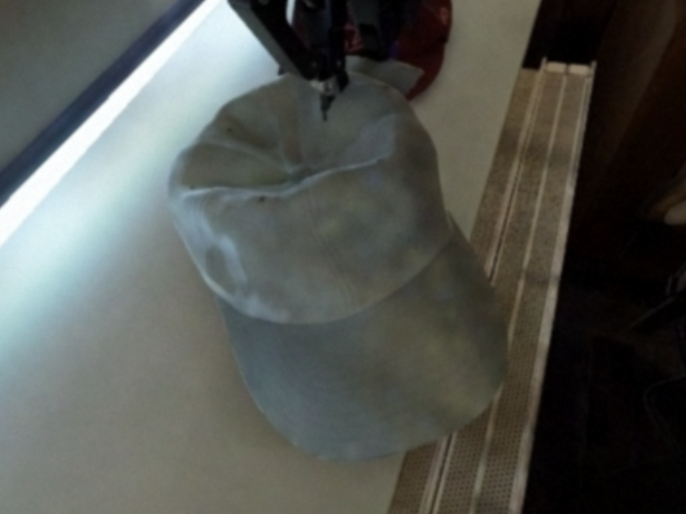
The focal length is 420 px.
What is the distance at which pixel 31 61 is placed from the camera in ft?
1.171

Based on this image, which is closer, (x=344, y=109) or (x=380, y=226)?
(x=380, y=226)

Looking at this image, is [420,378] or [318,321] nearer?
[420,378]

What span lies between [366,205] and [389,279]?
1.79 inches

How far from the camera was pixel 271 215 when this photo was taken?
224mm

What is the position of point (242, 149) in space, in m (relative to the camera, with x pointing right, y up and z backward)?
(-0.071, 0.075, -0.293)

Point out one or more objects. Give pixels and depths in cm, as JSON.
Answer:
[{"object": "light grey cap", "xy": [341, 311], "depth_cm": 24.5}]

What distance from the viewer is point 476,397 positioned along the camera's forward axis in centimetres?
22.7

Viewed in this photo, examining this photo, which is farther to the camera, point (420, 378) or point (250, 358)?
point (250, 358)

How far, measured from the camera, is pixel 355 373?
0.760ft

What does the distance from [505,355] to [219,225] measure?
6.95 inches

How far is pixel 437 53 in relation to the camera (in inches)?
19.28

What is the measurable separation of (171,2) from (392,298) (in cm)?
46.0

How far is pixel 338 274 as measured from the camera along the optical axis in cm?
24.1

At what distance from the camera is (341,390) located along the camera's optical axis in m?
0.231

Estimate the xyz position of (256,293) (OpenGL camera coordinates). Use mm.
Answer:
(-53, -22, -256)

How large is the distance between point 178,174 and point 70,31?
244 millimetres

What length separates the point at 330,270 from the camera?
0.788ft
